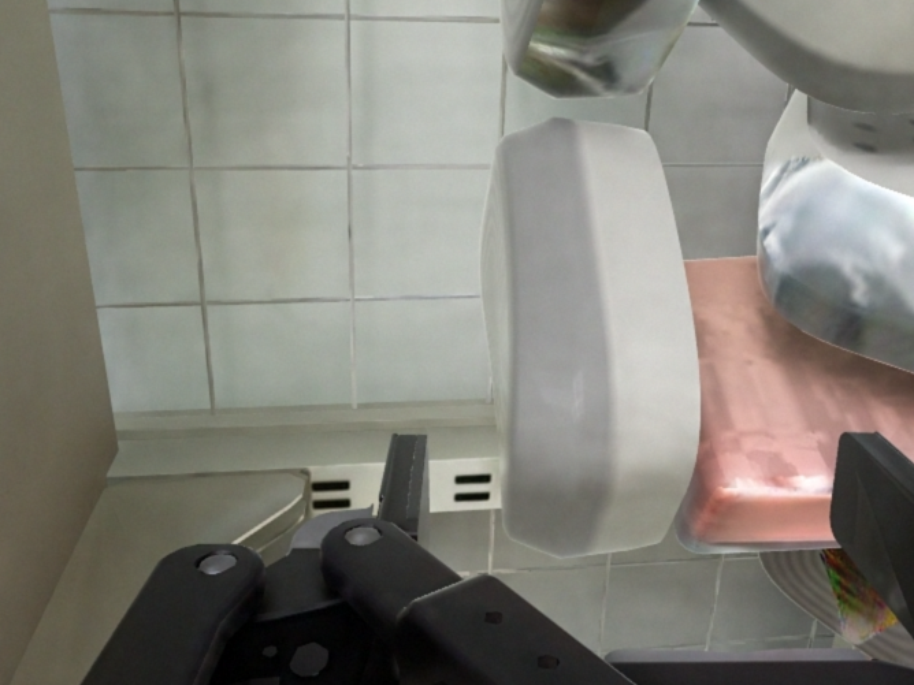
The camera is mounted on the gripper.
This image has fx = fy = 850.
- Find the gripper displacement, left-right and up-down in the camera view, that aligns it with the surface at column 697, row 503. (Unit: centimetres)
- Right: 3.1 centimeters, down: 3.9 centimeters.
- pointing at the surface at column 634, row 63: required horizontal and vertical move
(Unit: centimetres)
- Right: 1.8 centimeters, up: 7.9 centimeters.
- My fingers vs the surface at column 706, row 397: how far apart, left to right? (Unit: centimetres)
- Right: 3.7 centimeters.
- Can you tell how far the white dish near column 601, row 237 is from the camera? (Unit: centimetres)
- 22.7 centimeters.
- What's the forward offset of the surface at column 634, row 63 from the fingertips along the tool axis? (Unit: centimetres)
- 10.9 centimeters.
